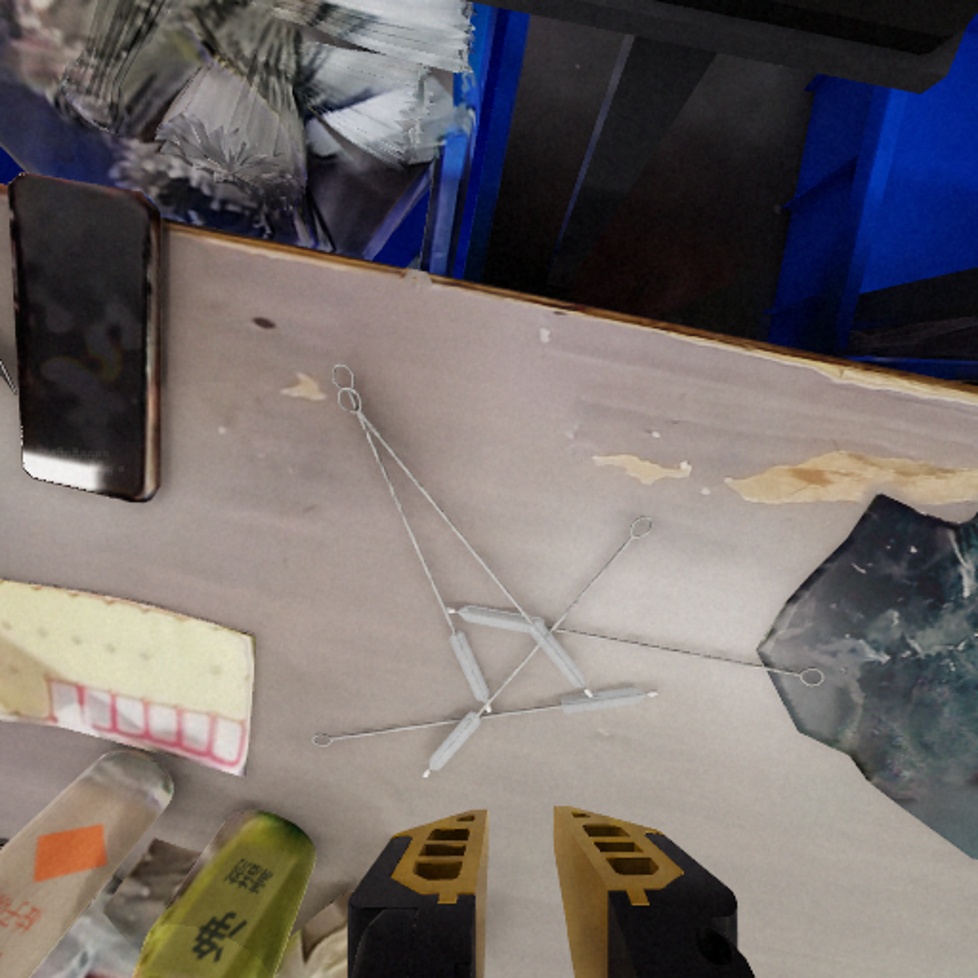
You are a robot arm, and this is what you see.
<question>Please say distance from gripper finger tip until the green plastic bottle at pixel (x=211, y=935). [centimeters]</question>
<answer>approx 26.1cm</answer>
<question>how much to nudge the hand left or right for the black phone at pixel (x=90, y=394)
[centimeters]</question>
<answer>Close to 23.2cm left.</answer>
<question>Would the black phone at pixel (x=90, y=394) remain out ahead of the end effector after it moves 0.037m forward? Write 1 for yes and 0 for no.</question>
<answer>1</answer>
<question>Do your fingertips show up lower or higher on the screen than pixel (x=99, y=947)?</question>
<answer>The fingertips are higher in the photo.</answer>
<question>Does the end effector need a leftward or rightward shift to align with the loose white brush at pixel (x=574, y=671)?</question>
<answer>Easy: right.</answer>
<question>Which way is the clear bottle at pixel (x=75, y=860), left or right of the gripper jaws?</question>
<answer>Left, I think.</answer>
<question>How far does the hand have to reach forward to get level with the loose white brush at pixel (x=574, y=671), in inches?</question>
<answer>4.6in in the pointing direction.</answer>
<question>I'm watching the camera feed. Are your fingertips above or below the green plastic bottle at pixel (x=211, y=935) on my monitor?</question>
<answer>The fingertips appear above the green plastic bottle at pixel (x=211, y=935) in the picture.</answer>
